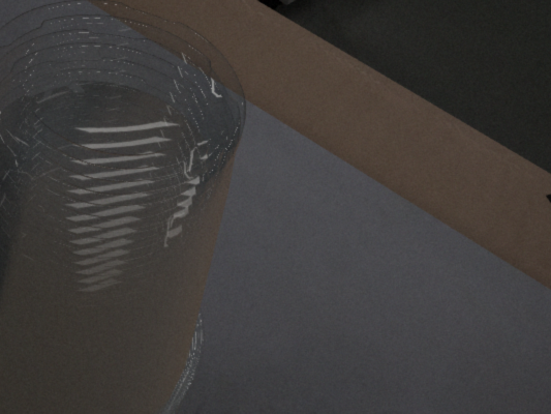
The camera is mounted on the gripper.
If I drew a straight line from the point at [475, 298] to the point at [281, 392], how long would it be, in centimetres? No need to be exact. 13
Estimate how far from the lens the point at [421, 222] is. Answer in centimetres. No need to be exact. 39
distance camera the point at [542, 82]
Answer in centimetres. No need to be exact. 178
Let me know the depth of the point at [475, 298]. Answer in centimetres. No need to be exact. 37
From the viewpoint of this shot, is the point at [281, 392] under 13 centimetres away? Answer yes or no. No.
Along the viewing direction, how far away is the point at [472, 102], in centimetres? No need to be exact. 163
